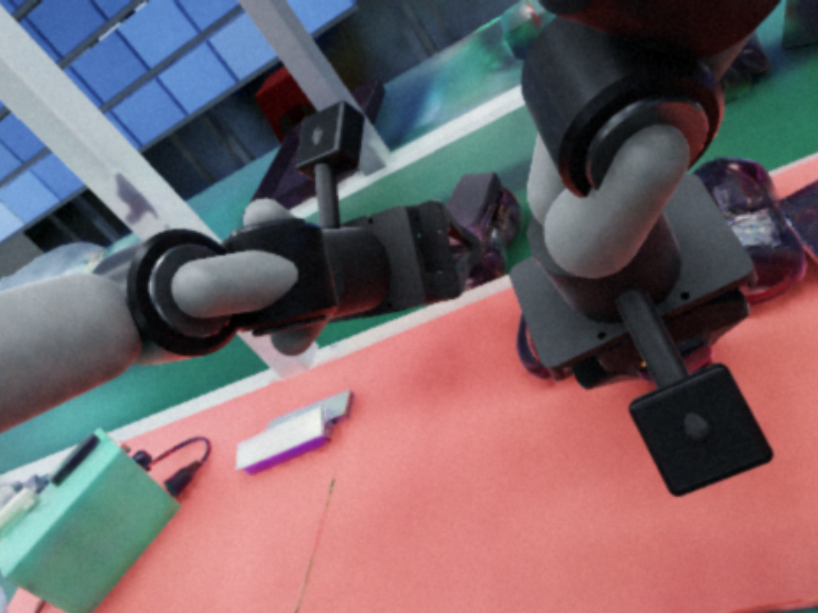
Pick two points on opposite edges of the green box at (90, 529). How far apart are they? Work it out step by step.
Physical size ≈ 10.2 cm
Edges: (47, 486), (130, 568)
Size in pixels = sqrt((130 - 47)^2 + (568 - 486)^2) = 117 px
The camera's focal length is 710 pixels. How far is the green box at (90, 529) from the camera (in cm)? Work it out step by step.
Depth = focal length * physical size / size in pixels = 710 * 10.2 / 117 = 61.9 cm
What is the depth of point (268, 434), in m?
0.599
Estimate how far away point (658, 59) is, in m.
0.220
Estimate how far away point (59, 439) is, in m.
0.966
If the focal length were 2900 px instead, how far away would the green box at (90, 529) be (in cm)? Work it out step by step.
Depth = focal length * physical size / size in pixels = 2900 * 10.2 / 117 = 252.8 cm
